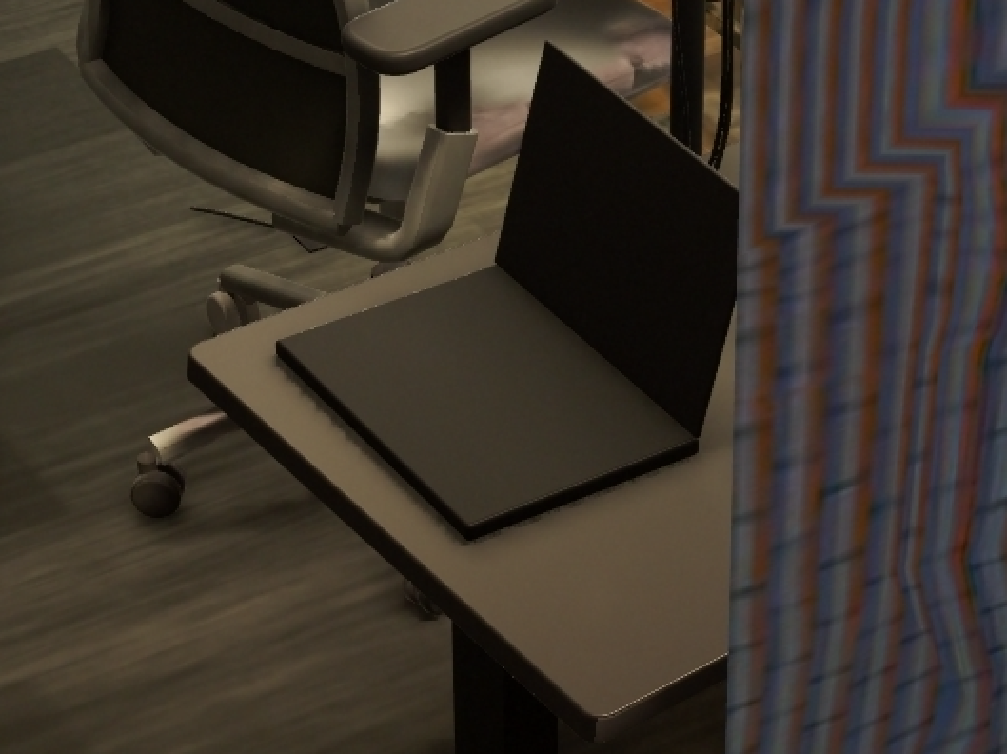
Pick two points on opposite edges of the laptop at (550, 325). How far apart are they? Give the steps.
Physical size ~ 38.0 cm
Endpoints: (409, 484), (700, 158)
Apparent size = sqrt((700 - 409)**2 + (484 - 158)**2) = 437 px
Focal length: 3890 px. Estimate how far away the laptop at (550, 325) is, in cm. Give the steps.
Distance from the camera = focal length * physical size / apparent size = 3890 * 38.0 / 437 = 338.3 cm
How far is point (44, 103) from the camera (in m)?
5.320
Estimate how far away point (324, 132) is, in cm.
411.7
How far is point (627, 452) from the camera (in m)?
3.410
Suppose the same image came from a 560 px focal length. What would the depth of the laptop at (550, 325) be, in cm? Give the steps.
Distance from the camera = focal length * physical size / apparent size = 560 * 38.0 / 437 = 48.7 cm
